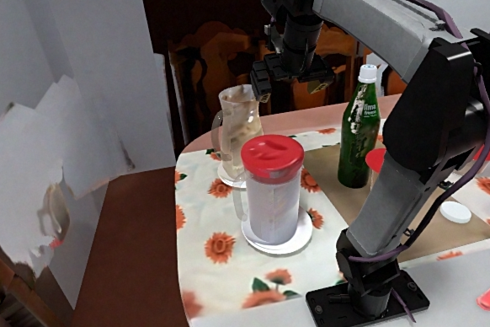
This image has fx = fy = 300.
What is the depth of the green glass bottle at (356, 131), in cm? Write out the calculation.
Real size ≈ 8.1 cm
Edge pixels: (341, 129), (377, 134)
Apparent size = √((377 - 341)² + (134 - 129)²) = 36 px
Depth = focal length × real size / apparent size = 300 × 8.1 / 36 = 67.5 cm
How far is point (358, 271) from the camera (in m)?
0.460
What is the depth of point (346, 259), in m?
0.460
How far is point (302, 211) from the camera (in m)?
0.708
